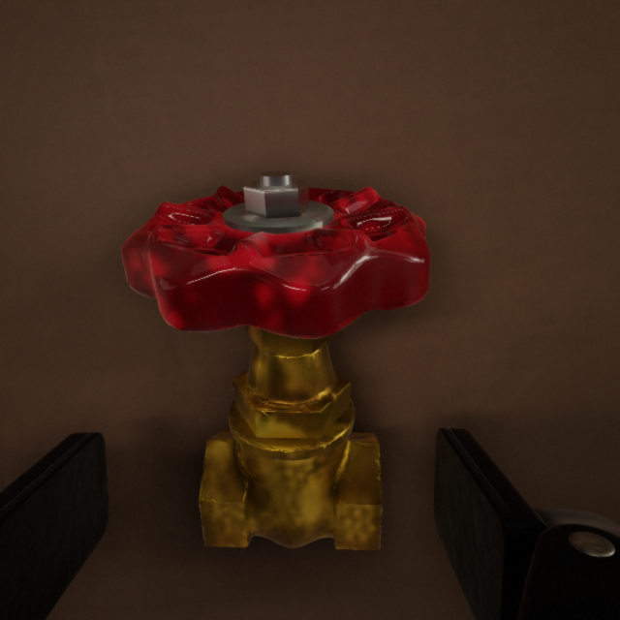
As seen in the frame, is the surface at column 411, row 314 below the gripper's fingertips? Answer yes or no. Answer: No.
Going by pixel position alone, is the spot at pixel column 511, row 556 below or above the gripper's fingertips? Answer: In the photo, the spot at pixel column 511, row 556 is below the gripper's fingertips.
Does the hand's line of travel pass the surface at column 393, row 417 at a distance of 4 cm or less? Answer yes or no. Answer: Yes
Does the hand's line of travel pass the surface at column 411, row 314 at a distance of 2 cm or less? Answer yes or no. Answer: No
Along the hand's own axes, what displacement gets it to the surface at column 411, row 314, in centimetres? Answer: In the end effector's own frame, reaching the surface at column 411, row 314 takes a move of 3.2 cm to the right, 3.1 cm up and 1.3 cm forward.
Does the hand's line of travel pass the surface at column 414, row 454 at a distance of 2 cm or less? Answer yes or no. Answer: No
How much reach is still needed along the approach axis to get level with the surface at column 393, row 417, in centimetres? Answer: The remaining forward travel before the fingers are even with the surface at column 393, row 417 is 1.3 cm.
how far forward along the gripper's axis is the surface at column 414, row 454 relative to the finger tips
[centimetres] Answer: In the pointing direction, the distance still to close between the jaws and the surface at column 414, row 454 is 1.3 cm.
